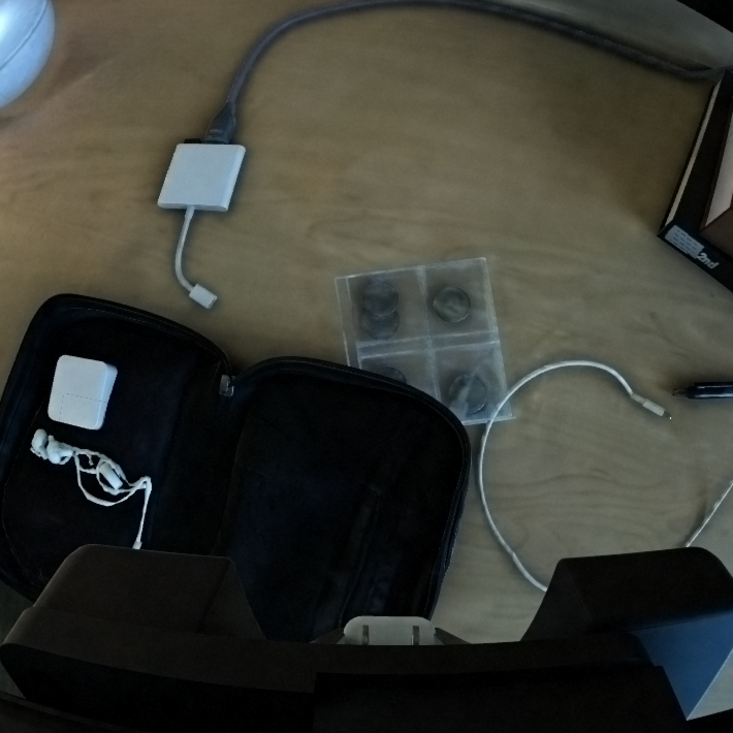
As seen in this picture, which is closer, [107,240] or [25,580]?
[25,580]

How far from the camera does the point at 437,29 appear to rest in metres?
0.382

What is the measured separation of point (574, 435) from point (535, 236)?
13.8cm

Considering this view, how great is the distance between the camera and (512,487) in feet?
1.036

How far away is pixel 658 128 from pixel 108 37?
0.512m

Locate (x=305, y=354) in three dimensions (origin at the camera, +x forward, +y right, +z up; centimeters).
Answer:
(33.8, -4.0, 0.8)

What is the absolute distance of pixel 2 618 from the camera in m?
1.051

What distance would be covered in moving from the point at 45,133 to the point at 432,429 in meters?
0.429

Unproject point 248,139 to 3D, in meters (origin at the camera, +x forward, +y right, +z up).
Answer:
(0.371, -0.091, 0.174)

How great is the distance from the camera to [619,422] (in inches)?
12.53

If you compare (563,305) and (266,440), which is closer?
(266,440)

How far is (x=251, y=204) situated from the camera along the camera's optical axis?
1.181 ft

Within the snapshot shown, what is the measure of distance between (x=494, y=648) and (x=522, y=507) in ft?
0.977

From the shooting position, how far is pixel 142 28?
0.405m

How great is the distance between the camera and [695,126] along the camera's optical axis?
0.355m

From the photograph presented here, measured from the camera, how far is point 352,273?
1.135 ft

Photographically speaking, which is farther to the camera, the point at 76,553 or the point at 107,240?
the point at 107,240
